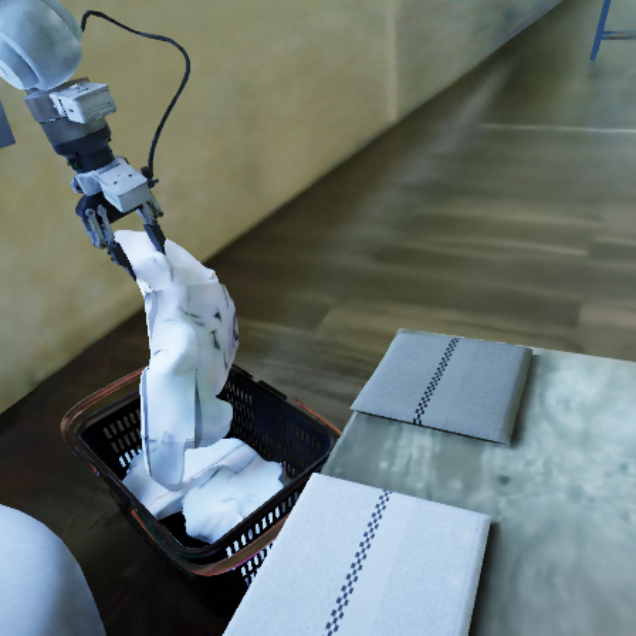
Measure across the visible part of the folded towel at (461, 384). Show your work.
Physical size ~ 14.3 cm
Opposite edges: (379, 366), (520, 397)
Apparent size = sqrt((520 - 379)**2 + (397 - 366)**2) = 144 px
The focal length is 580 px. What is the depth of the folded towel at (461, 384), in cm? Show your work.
Depth = focal length * physical size / apparent size = 580 * 14.3 / 144 = 57.6 cm
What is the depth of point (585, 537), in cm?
42.0
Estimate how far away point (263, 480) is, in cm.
90.2
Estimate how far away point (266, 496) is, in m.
0.882
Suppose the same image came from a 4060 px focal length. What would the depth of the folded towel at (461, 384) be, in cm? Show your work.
Depth = focal length * physical size / apparent size = 4060 * 14.3 / 144 = 403.2 cm
